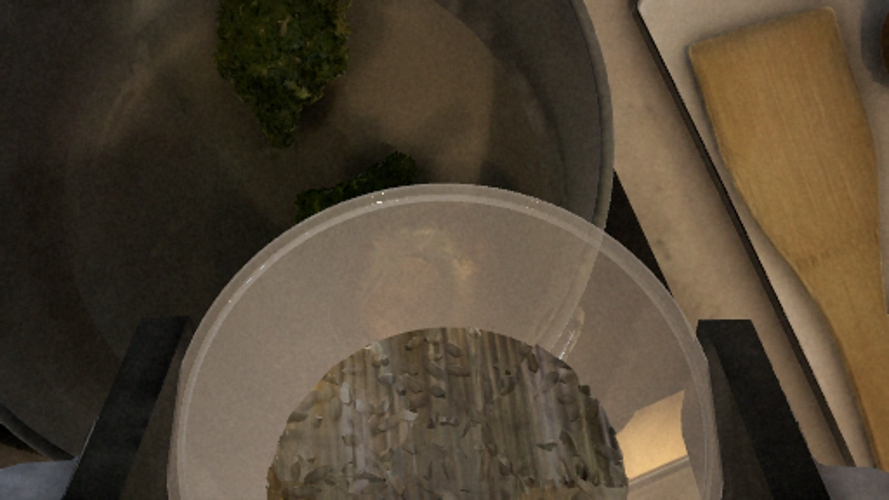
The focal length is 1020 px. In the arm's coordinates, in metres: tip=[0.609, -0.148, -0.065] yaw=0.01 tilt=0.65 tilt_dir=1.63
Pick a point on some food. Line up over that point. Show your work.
Food: pixel (297, 42)
Where the gripper would land: (448, 348)
Offset right in the image ≈ -0.056 m
Offset up in the image ≈ 0.106 m
Image right, in the arm's axes = (cos(yaw), sin(yaw)) = (cos(0.01), sin(0.01)) = (1.000, 0.010)
Image up, in the arm's axes = (-sin(yaw), cos(yaw)) = (-0.010, 1.000)
Move = offset right * image right + offset up * image up = -0.056 * (1.000, 0.010) + 0.106 * (-0.010, 1.000) = (-0.057, 0.105) m
Goal = tip + move = (0.609, -0.148) + (-0.057, 0.105) = (0.552, -0.043) m
Distance to move = sqrt((-0.057)^2 + 0.105^2) = 0.119 m
Lined up before moving (within 0.02 m)? 0.119 >= 0.02, so no
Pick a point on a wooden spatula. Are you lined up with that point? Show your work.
Wooden spatula: pixel (816, 200)
Where the gripper would land: (448, 348)
Offset right in the image ≈ 0.143 m
Offset up in the image ≈ 0.064 m
Image right, in the arm's axes = (cos(yaw), sin(yaw)) = (cos(0.01), sin(0.01)) = (1.000, 0.010)
Image up, in the arm's axes = (-sin(yaw), cos(yaw)) = (-0.010, 1.000)
Move = offset right * image right + offset up * image up = 0.143 * (1.000, 0.010) + 0.064 * (-0.010, 1.000) = (0.142, 0.065) m
Goal = tip + move = (0.609, -0.148) + (0.142, 0.065) = (0.751, -0.083) m
Distance to move = sqrt(0.142^2 + 0.065^2) = 0.156 m
Lined up (within 0.02 m)? 0.156 >= 0.02, so no
